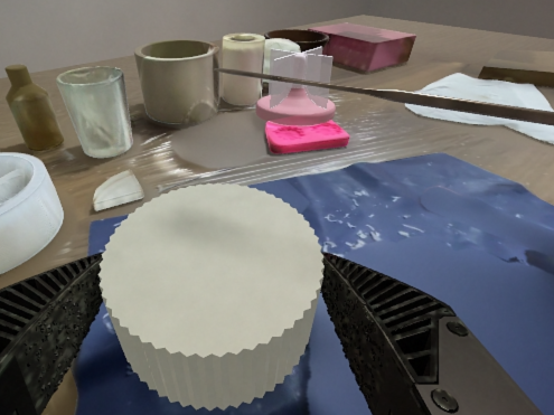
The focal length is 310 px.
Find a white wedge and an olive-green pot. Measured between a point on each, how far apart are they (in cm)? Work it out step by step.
White wedge: at (116, 185), depth ≈ 25.0 cm
Olive-green pot: at (169, 92), depth ≈ 33.6 cm
Gap across the image ≈ 10.7 cm
Depth gap = 33.6 - 25.0 = 8.6 cm
Distance = √(gap across the image² + depth gap²) = √(10.7² + 8.6²) = 13.7 cm
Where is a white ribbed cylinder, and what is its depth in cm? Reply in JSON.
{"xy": [218, 295], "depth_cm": 10.5}
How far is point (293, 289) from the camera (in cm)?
10.7
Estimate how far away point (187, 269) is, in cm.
11.4
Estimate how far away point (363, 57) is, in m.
0.519
